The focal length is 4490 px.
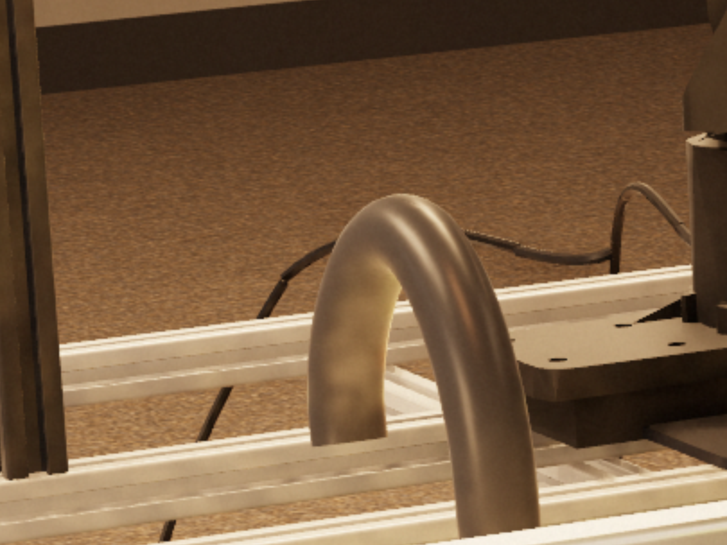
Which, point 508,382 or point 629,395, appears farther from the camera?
point 629,395

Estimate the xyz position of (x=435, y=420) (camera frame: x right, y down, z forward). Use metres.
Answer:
(0.023, 0.047, 1.414)

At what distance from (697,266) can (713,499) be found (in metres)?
0.12

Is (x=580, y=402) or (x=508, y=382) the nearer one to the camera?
(x=508, y=382)

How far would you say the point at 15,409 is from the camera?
136.0cm

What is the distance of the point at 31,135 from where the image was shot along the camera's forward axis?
1.35 meters

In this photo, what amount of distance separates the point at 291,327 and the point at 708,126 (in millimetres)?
273

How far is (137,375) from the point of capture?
5.216 ft

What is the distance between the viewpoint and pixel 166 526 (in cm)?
163.5

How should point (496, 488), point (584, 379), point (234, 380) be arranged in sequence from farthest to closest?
1. point (234, 380)
2. point (584, 379)
3. point (496, 488)

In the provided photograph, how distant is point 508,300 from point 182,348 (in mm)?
126

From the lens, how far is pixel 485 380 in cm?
83.5

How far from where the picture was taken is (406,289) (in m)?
0.85

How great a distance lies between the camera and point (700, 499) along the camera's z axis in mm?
1303

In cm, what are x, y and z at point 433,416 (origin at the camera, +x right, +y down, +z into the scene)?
(2.2, 4.6, 142.4)

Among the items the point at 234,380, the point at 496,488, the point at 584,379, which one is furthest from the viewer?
the point at 234,380

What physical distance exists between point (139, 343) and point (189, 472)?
20.5cm

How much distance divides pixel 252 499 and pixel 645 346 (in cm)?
13.1

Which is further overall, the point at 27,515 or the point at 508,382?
the point at 27,515

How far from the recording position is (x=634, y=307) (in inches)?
65.21

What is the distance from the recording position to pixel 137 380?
1584mm

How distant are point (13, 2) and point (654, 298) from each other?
0.39 meters

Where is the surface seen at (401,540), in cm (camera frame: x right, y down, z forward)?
(1.1, 7.6, 127.1)
